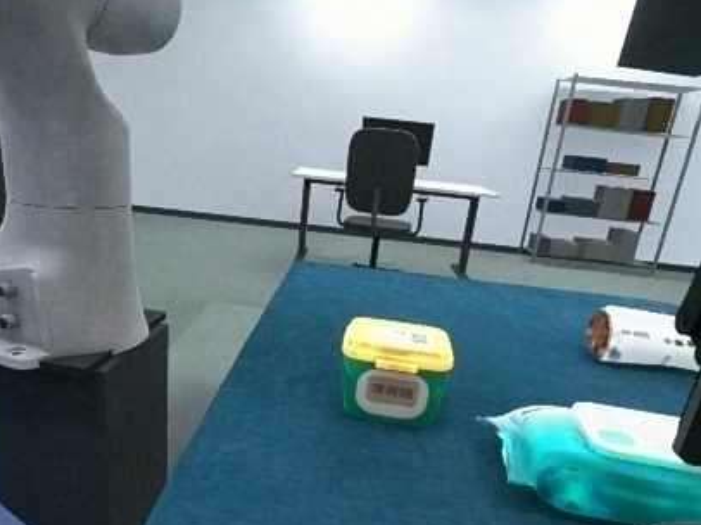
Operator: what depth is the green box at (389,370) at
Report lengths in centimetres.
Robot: 42.1
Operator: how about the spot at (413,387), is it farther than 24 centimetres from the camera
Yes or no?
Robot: yes
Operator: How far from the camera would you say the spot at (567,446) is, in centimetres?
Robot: 35.6
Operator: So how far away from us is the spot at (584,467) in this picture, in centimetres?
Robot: 33.9
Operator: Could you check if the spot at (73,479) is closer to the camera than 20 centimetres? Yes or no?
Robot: no
